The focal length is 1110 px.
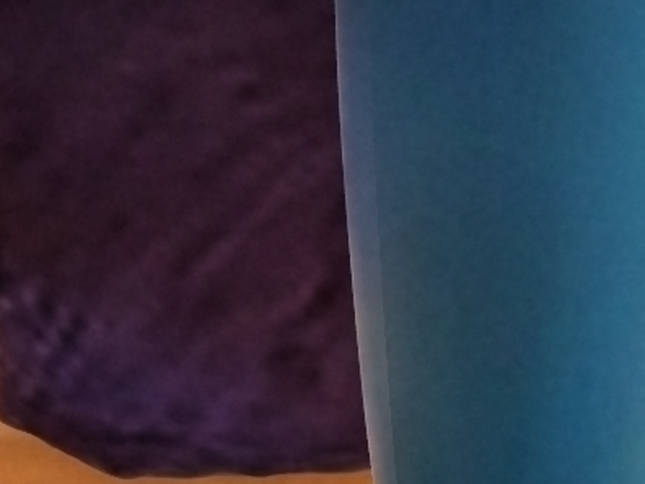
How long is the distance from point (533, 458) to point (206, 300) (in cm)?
5.0

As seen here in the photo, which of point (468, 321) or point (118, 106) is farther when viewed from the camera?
point (118, 106)

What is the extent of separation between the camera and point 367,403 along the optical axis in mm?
69

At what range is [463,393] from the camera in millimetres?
62

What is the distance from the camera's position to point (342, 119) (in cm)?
6.1

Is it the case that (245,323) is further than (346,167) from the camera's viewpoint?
Yes

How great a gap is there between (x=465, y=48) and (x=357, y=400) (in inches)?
2.50

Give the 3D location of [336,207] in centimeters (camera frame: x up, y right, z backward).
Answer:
(0.3, 0.1, -10.2)

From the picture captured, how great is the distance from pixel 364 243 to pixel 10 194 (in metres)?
0.053

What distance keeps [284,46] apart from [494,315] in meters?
0.043

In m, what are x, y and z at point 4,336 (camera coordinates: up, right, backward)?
(-0.009, -0.032, -0.114)

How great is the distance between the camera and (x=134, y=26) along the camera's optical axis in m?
0.095

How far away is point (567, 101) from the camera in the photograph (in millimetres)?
54

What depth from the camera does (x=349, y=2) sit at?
57 mm

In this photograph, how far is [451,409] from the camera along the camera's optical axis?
0.063 metres

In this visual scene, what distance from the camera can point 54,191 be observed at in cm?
10.4

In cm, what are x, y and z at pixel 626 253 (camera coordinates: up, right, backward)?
(-0.1, 1.6, -5.8)

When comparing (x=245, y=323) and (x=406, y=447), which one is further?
(x=245, y=323)

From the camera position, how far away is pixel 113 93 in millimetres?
98

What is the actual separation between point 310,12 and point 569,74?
0.043m
